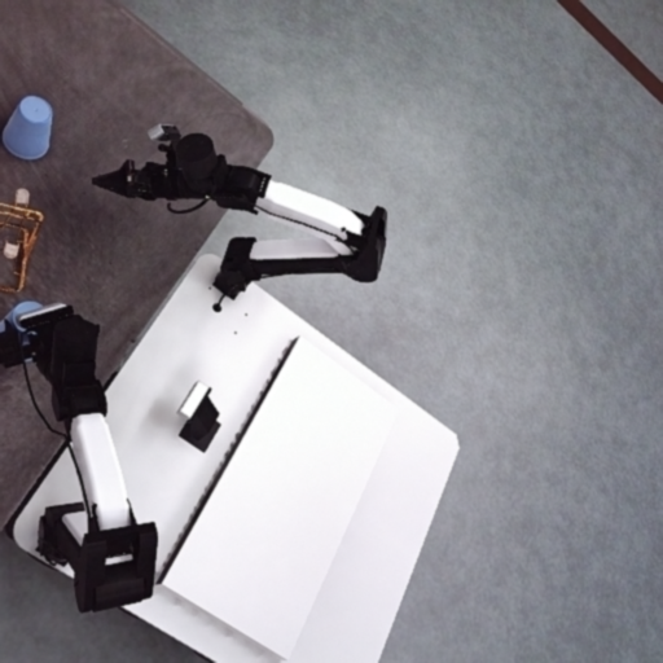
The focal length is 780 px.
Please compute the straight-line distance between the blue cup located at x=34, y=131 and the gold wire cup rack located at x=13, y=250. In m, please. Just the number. 0.27
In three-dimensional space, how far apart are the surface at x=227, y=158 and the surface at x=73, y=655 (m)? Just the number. 1.27
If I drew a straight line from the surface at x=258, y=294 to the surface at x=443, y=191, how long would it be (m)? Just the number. 1.64
